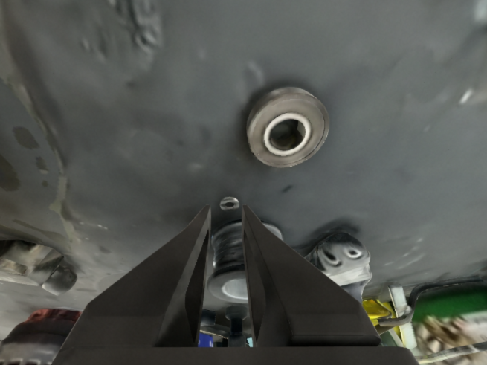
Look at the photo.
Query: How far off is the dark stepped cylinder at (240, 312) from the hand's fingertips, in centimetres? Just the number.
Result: 20.4
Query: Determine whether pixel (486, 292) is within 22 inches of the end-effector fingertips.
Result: Yes.
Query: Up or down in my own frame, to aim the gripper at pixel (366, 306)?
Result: down
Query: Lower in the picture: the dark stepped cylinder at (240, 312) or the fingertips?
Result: The dark stepped cylinder at (240, 312).
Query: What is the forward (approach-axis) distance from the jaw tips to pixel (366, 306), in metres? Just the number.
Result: 0.018
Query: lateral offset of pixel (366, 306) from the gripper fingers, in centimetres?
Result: right 17.1
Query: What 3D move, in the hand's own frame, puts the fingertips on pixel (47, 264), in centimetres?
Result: left 15.3; down 6.4; forward 0.6
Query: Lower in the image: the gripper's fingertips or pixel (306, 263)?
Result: Pixel (306, 263).
